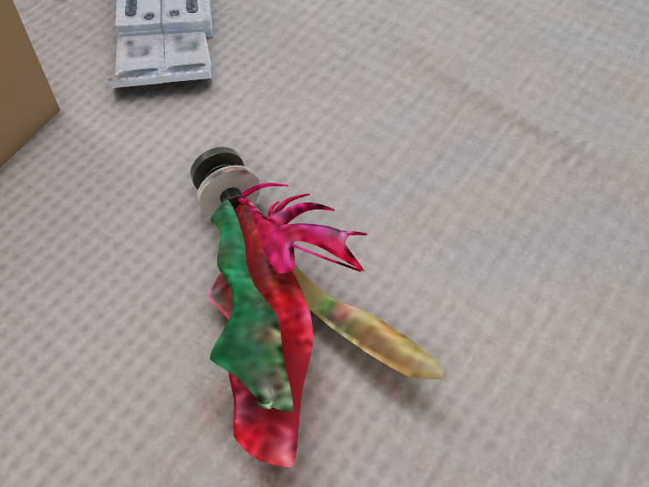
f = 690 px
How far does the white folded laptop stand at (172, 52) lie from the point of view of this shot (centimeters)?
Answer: 42.5 cm
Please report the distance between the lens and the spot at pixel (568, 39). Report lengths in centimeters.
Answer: 43.7 cm
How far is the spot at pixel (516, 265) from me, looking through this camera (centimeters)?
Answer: 34.1 cm
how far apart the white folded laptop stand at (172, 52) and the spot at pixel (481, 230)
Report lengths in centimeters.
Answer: 22.0 cm
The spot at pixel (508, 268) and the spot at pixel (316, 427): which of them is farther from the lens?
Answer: the spot at pixel (508, 268)
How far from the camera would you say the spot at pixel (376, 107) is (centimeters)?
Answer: 40.3 cm
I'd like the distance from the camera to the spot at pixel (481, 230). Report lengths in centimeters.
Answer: 35.3 cm
